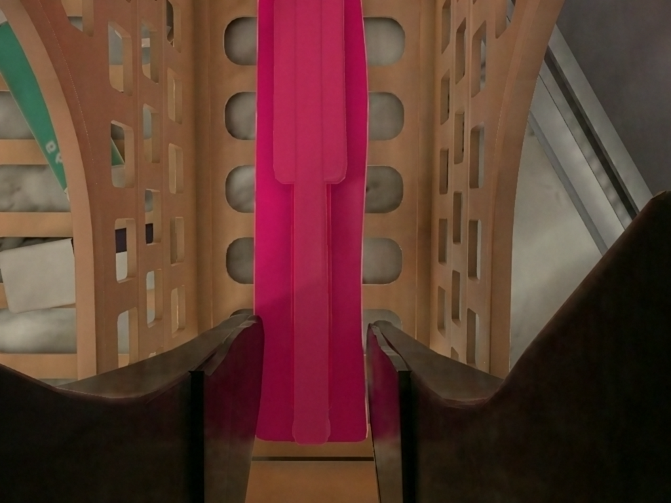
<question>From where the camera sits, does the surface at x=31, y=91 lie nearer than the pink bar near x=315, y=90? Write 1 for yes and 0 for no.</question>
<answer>0</answer>
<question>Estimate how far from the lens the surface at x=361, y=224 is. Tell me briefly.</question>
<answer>Depth: 135 millimeters.</answer>
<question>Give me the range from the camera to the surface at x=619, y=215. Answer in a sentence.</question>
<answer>It's roughly 249 millimeters from the lens.</answer>
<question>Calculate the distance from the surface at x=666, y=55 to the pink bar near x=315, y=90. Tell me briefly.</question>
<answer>Roughly 128 millimeters in a straight line.</answer>
